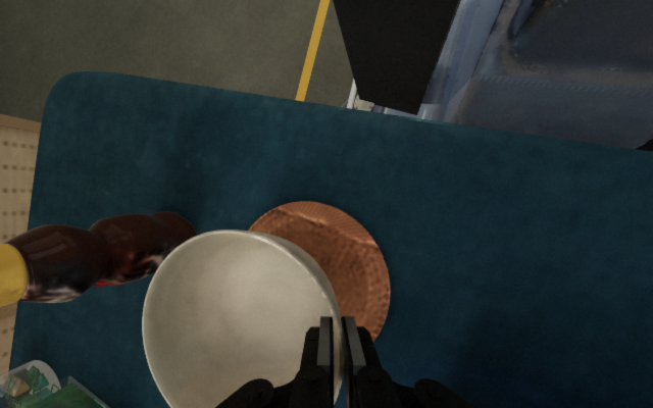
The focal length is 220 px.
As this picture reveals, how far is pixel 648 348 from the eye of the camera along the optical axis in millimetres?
146

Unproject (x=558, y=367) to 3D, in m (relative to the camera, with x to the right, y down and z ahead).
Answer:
(0.169, 0.120, 0.160)

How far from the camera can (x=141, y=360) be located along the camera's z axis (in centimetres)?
27.1

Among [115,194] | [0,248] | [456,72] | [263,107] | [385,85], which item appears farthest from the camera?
[456,72]

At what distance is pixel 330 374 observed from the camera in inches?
3.30

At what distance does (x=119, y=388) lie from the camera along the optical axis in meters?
0.282

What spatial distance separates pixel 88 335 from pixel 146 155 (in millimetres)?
261

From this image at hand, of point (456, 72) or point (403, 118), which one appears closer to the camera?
point (403, 118)

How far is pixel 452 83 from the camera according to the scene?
0.474 m

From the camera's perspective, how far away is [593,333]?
154 millimetres

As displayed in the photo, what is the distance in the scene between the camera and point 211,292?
0.527 ft

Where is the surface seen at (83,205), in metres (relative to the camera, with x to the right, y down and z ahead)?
(-0.327, 0.002, 0.294)

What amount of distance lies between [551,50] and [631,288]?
271 mm

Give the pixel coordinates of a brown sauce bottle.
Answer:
[73,270]

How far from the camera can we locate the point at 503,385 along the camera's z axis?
169 mm

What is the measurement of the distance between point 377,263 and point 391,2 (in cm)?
28.0
